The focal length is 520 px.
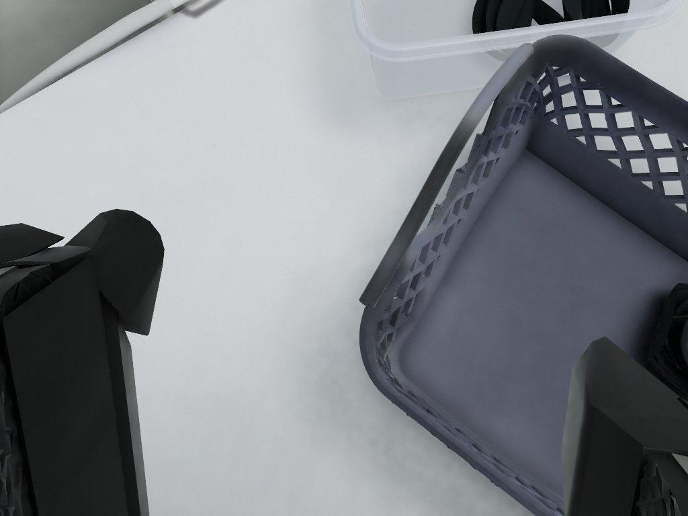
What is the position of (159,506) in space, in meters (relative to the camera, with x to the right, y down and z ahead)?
(-0.076, 0.103, 0.216)

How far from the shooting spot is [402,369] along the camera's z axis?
226 millimetres

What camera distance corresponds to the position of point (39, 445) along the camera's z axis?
0.050 metres

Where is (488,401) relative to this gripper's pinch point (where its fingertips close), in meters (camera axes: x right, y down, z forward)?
(0.057, 0.039, 0.130)

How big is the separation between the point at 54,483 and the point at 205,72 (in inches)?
10.36

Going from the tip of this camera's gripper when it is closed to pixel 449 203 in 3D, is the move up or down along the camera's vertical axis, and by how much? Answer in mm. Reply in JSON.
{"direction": "up", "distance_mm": 41}

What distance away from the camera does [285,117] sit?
27.0 cm

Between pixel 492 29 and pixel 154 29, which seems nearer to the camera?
pixel 492 29

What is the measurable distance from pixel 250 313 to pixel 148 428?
65 millimetres

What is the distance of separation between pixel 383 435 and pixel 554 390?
0.074 m

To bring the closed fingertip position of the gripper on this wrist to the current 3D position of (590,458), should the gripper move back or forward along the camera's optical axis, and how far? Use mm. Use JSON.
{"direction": "back", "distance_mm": 23}

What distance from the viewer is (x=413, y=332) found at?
0.756 feet

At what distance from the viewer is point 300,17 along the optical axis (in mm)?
290

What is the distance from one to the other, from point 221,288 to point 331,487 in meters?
0.100

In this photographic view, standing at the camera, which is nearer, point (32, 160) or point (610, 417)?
point (610, 417)

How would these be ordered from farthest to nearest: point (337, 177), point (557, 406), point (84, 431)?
point (337, 177)
point (557, 406)
point (84, 431)

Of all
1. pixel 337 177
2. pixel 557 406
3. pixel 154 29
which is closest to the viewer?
pixel 557 406

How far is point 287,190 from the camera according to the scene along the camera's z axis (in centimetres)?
25.8

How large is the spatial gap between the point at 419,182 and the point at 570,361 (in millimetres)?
106

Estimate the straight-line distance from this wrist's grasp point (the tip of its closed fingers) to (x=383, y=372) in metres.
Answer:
0.088

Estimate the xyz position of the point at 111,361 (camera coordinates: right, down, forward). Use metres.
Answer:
(-0.029, 0.013, 0.064)

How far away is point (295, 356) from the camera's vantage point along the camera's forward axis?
233mm

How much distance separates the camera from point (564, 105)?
0.265 meters

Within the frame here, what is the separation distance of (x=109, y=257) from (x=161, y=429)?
188 millimetres

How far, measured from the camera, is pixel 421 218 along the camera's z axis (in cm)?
16.7

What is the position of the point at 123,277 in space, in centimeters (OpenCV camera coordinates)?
(-2.6, 0.2, 6.3)

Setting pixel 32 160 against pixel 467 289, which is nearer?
pixel 467 289
